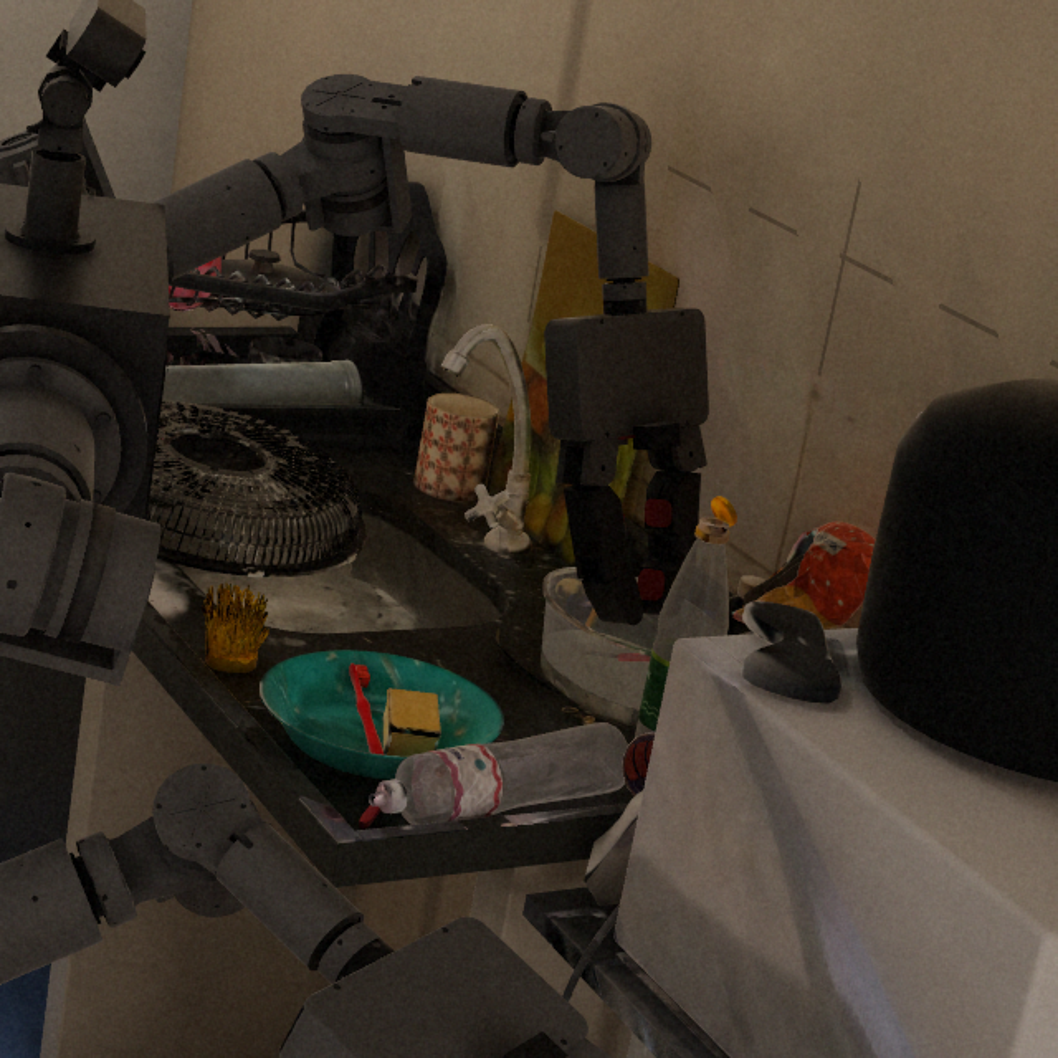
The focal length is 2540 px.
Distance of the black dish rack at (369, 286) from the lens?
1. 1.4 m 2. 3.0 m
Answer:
2
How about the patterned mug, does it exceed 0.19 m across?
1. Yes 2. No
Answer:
2
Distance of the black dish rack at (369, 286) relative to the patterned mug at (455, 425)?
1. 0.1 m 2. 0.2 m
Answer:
2
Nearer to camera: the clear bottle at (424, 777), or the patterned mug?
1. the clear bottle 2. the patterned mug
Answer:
1
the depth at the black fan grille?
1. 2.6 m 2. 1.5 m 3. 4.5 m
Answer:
1
